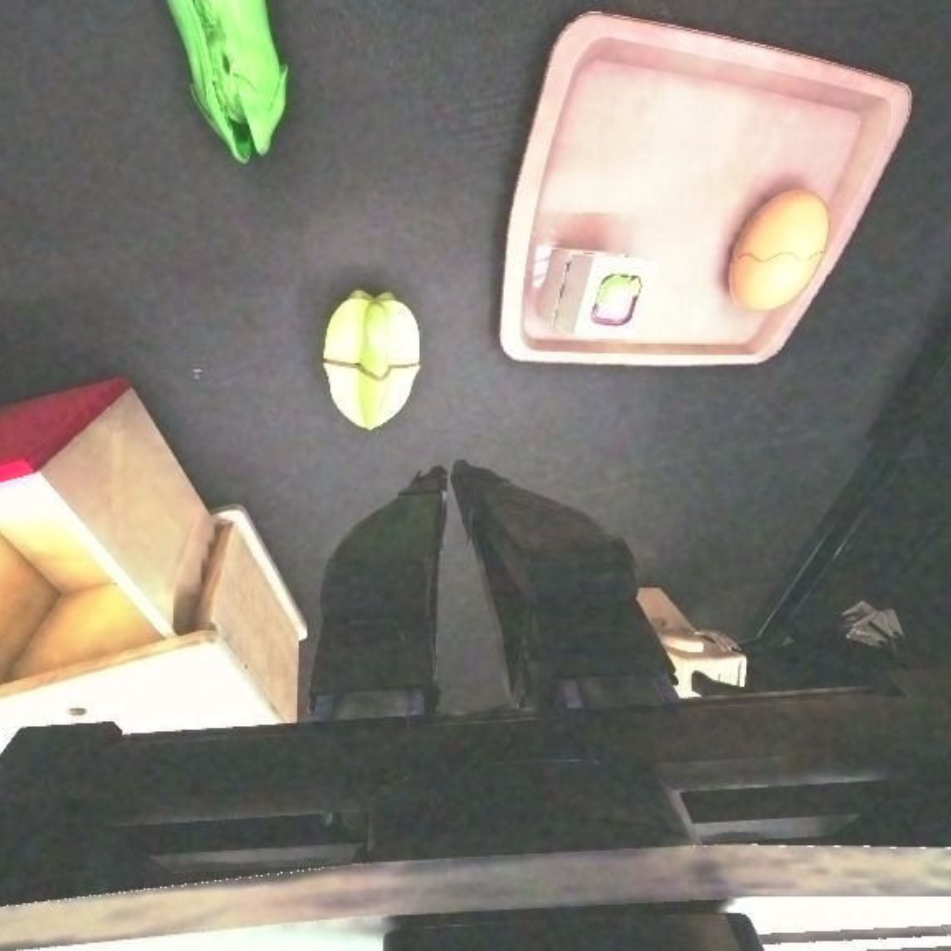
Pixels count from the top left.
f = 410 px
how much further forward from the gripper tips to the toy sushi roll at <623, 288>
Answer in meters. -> about 0.096 m
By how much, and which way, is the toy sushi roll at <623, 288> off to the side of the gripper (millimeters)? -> 94 mm to the right
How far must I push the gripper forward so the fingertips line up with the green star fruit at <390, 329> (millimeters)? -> about 86 mm
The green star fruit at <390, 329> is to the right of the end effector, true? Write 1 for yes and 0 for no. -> 0
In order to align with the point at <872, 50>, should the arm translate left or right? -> right
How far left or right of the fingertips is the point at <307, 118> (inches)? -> 2.2 in to the left
